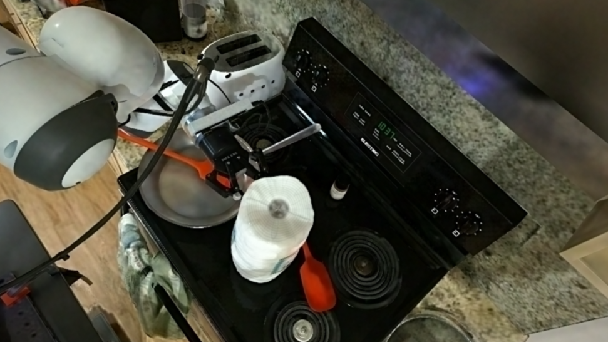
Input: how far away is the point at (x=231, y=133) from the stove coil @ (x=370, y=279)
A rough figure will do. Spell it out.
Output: Fifty-two centimetres.
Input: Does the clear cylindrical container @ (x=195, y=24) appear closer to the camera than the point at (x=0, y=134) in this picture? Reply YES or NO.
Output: NO.
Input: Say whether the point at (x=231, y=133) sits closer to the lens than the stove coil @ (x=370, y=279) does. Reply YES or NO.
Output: YES.
